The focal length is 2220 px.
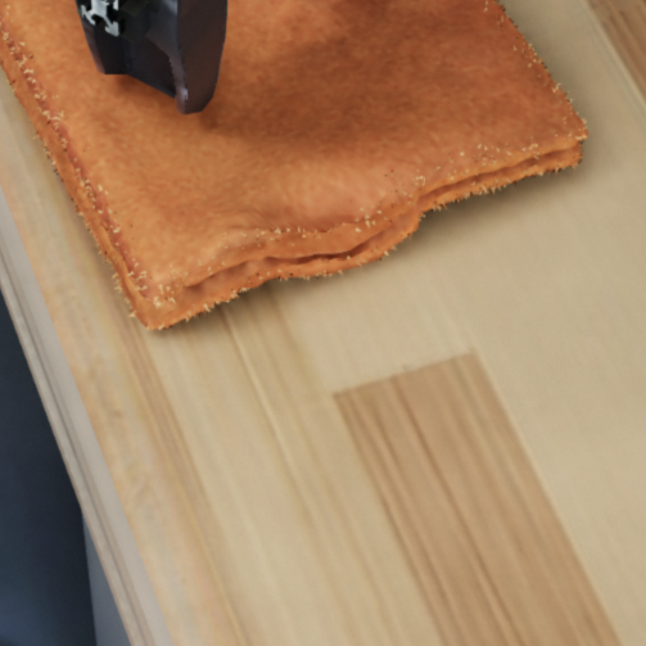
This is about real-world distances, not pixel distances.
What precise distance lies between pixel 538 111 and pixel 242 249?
0.07m

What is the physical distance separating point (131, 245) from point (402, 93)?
6.7 centimetres

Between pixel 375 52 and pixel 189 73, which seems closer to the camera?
pixel 189 73

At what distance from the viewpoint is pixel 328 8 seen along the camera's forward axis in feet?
1.55

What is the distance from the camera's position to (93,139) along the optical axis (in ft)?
1.48

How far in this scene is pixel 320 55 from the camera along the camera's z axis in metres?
0.47

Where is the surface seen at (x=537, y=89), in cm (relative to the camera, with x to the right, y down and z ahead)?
(4.4, -4.9, 46.2)

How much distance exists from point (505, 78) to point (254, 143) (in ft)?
0.18

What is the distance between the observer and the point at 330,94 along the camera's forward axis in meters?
0.46

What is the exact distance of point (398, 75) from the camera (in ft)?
1.51

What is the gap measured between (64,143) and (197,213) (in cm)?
3.5

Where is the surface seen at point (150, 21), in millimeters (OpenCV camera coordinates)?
(-33, -57, 421)

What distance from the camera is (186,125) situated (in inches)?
17.94

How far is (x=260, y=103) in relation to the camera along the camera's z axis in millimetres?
460

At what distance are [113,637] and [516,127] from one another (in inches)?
11.93

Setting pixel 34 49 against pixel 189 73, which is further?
pixel 34 49

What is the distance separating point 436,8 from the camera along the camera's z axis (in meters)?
0.47

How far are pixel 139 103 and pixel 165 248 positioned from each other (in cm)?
4.2

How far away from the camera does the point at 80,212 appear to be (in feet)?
1.48

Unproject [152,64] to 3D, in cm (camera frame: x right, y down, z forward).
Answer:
(-3.5, -5.3, 45.5)
